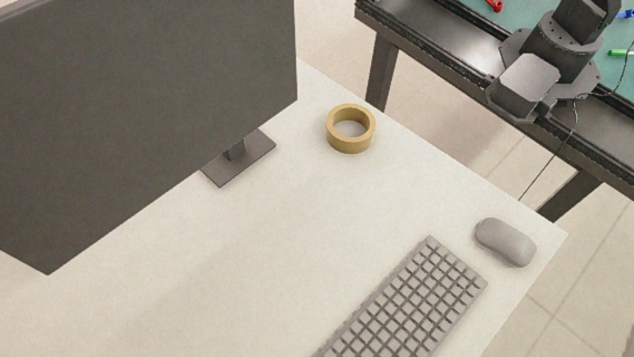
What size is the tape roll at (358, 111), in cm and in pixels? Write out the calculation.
Actual span ≈ 10.2 cm
Edges: (350, 102), (350, 153)
Apparent span = 153 - 102 = 51 px
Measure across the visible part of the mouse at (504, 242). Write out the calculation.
Actual span ≈ 5.4 cm
Edges: (497, 254), (515, 227)
Apparent span = √((515 - 497)² + (254 - 227)²) = 32 px
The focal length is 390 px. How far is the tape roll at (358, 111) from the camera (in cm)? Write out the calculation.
Depth = focal length · actual span / apparent span = 390 · 10.2 / 51 = 78.0 cm
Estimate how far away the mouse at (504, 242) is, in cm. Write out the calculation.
Depth = focal length · actual span / apparent span = 390 · 5.4 / 32 = 65.8 cm
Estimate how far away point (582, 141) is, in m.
0.75
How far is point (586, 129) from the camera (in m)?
0.79
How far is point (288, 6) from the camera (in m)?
0.52
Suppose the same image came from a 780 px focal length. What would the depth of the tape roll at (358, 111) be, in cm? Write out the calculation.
Depth = focal length · actual span / apparent span = 780 · 10.2 / 51 = 156.0 cm
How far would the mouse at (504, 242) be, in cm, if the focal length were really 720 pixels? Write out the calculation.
Depth = focal length · actual span / apparent span = 720 · 5.4 / 32 = 121.5 cm
